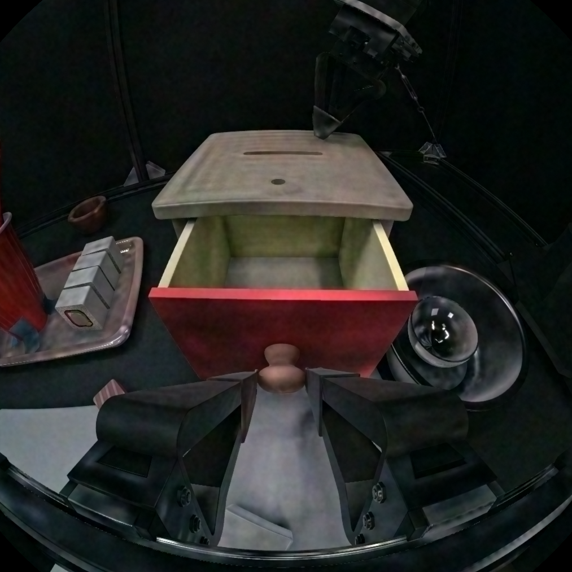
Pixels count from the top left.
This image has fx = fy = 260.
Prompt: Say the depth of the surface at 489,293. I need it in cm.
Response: 17.0

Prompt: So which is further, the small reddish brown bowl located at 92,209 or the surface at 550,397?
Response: small reddish brown bowl located at 92,209

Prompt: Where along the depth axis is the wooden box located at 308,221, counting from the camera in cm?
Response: 20.7

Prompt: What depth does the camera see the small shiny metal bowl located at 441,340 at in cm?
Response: 18.9

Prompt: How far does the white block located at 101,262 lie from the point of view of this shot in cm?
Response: 20.1

